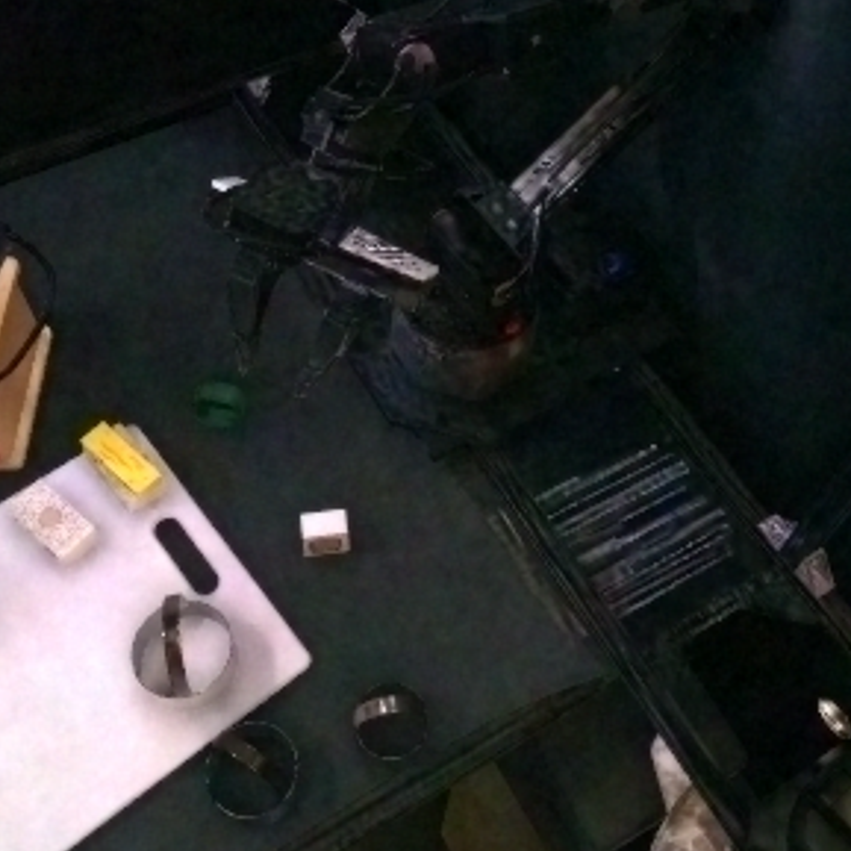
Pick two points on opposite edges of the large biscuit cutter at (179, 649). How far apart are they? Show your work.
Real size ≈ 8.4 cm
Endpoints: (147, 617), (223, 693)
Size in the image = √((223 - 147)² + (693 - 617)²) = 107 px
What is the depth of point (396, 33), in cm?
61.6
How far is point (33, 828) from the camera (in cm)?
73.1
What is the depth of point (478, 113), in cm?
114.7
